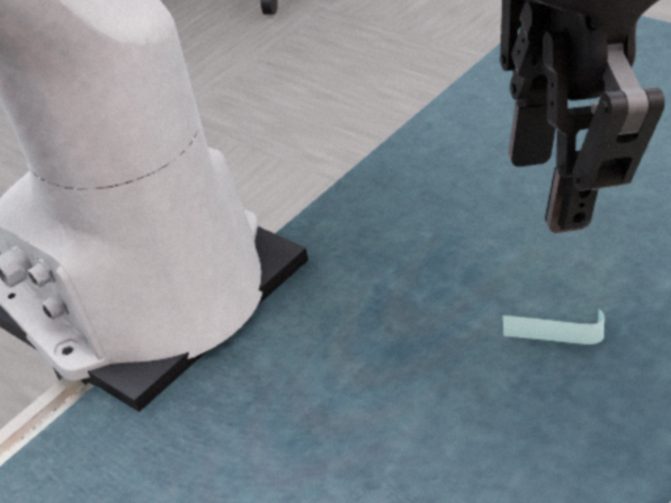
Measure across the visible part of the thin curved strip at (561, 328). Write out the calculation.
Real size ≈ 6.6 cm
Edges: (503, 333), (604, 326)
Apparent size = √((604 - 503)² + (333 - 326)²) = 101 px
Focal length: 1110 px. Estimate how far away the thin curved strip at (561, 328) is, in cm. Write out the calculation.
Depth = focal length × real size / apparent size = 1110 × 6.6 / 101 = 72.5 cm
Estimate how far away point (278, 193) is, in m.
2.08
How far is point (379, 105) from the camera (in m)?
2.26
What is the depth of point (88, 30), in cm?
58.8
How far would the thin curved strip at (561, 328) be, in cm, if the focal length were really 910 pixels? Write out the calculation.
Depth = focal length × real size / apparent size = 910 × 6.6 / 101 = 59.5 cm
